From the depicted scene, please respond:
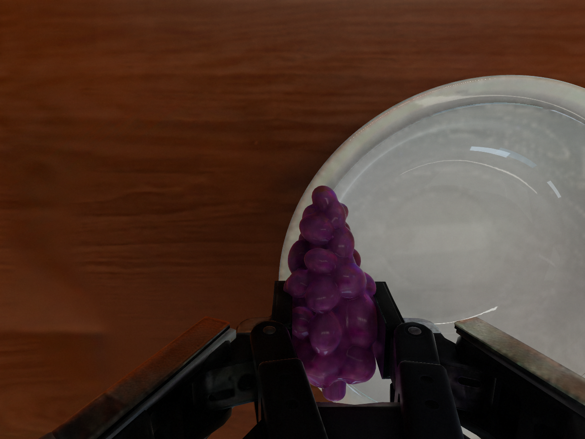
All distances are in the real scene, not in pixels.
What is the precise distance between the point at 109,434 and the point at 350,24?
237 mm

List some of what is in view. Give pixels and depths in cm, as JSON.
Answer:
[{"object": "purple grapes", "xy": [322, 244], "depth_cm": 15.8}]

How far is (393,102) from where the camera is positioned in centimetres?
26.4

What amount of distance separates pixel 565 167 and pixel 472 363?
169 millimetres

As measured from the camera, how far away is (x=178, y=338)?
0.122 meters

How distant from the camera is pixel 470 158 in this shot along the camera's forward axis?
263 millimetres

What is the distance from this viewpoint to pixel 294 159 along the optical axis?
275mm

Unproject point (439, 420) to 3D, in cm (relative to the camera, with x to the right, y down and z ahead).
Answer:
(3.2, 4.3, 9.2)

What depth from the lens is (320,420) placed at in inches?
3.67

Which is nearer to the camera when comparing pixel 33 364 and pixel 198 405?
pixel 198 405

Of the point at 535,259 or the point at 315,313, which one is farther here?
the point at 535,259

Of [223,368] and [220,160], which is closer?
[223,368]

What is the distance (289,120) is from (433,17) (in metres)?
0.101

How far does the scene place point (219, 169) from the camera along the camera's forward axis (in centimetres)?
27.7

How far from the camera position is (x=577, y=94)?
0.633 ft

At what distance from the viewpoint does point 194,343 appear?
0.394 ft

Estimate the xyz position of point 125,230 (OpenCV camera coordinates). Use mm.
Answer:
(-112, 8, 289)

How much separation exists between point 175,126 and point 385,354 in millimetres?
192
